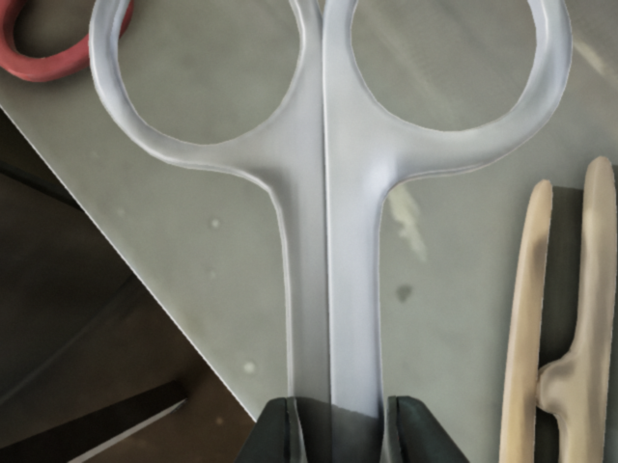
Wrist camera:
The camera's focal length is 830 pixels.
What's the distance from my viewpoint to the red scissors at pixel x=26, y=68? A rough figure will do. 20 cm
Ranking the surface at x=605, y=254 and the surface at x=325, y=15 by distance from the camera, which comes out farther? the surface at x=605, y=254
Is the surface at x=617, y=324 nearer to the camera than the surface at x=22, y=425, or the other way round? the surface at x=617, y=324
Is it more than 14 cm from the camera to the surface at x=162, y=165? yes
